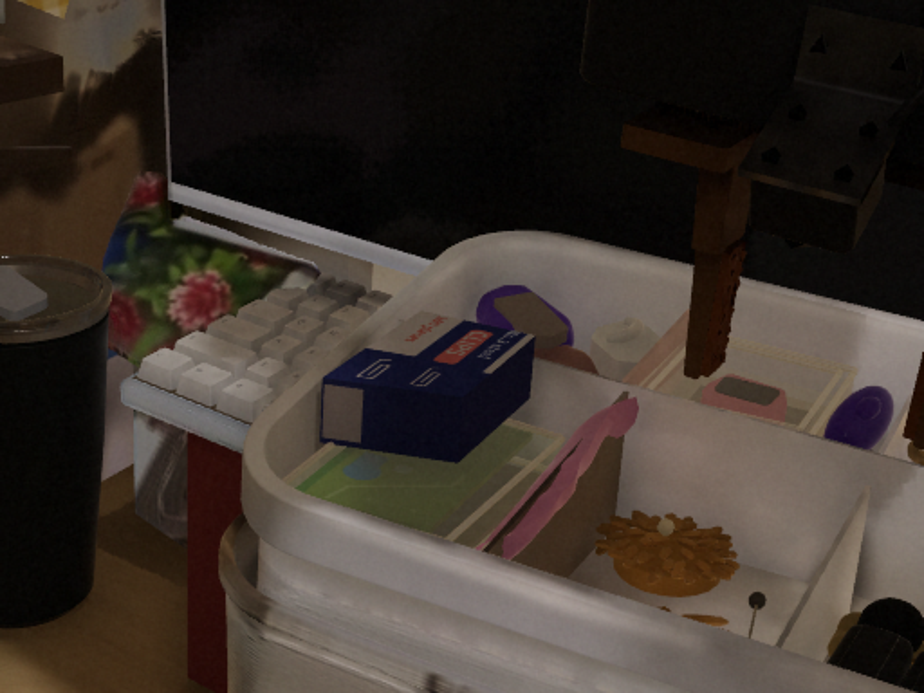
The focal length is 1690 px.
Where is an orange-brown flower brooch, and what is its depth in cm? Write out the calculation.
Location: (677, 558)
Edges: (595, 550), (736, 558)
Size in the image = √((736 - 595)² + (558 - 550)²) = 141 px
Actual size ≈ 4.2 cm
Distance from the camera = focal length · actual size / size in the image = 1690 · 4.2 / 141 = 50.3 cm
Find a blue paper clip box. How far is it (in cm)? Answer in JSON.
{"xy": [419, 392], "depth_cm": 48.4}
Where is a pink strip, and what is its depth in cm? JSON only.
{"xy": [542, 511], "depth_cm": 45.4}
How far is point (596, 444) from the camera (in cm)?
48.7
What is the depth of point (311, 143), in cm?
78.3
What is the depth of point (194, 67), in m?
0.807
